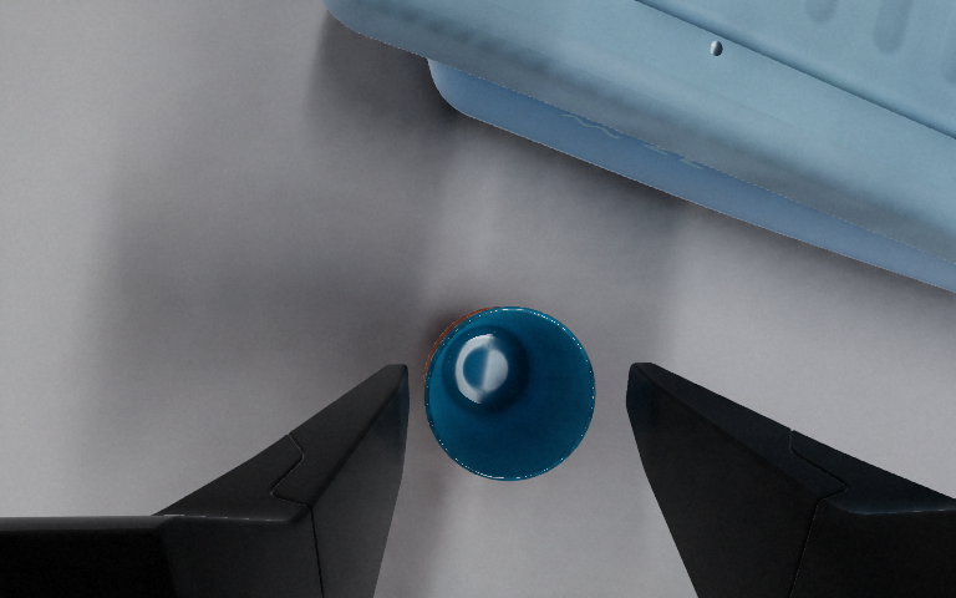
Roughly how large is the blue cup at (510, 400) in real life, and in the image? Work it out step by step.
Actual size ≈ 4.1 cm
Edge pixels: (510, 306), (510, 480)
Size in the image = 480 - 306 = 174 px
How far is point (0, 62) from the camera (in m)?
0.18
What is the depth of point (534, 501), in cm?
19.8
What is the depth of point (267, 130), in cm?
19.0
